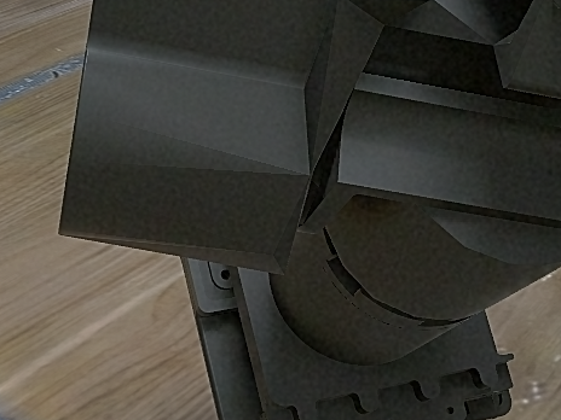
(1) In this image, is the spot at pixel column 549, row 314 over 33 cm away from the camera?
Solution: yes
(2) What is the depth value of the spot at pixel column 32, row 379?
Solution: about 46.7 cm
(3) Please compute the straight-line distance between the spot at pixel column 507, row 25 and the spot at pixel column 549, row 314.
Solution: about 35.0 cm
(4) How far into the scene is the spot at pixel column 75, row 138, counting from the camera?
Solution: about 19.9 cm
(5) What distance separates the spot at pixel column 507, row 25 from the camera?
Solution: about 20.9 cm
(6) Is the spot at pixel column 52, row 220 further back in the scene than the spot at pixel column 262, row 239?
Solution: yes
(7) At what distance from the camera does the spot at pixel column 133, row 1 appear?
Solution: about 19.8 cm
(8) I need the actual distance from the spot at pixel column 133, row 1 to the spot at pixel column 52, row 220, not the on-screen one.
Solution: about 41.1 cm
